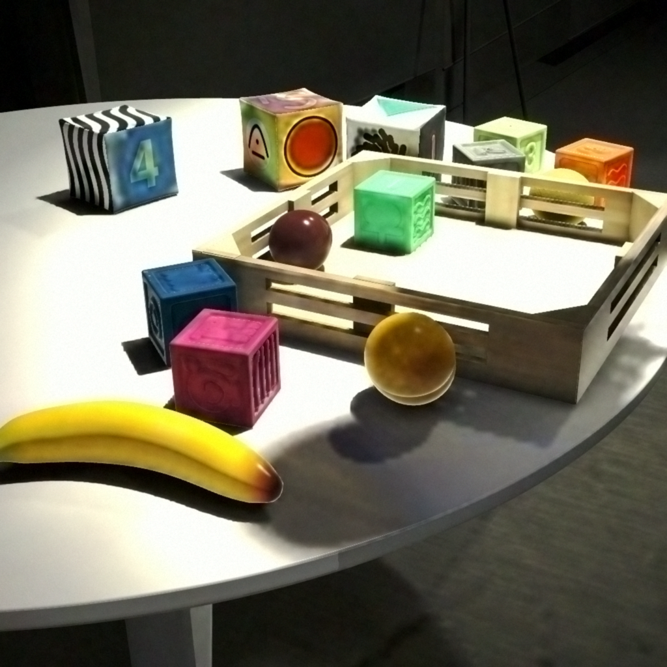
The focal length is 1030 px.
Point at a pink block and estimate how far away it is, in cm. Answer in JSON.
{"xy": [226, 380], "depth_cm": 63.2}
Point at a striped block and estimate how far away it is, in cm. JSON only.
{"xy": [135, 169], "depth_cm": 99.1}
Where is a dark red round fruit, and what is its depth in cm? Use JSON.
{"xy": [296, 234], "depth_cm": 81.0}
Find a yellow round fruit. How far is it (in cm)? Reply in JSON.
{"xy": [395, 364], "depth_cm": 63.0}
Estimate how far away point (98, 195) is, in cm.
99.7
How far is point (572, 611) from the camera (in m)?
1.545
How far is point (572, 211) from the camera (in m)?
0.895
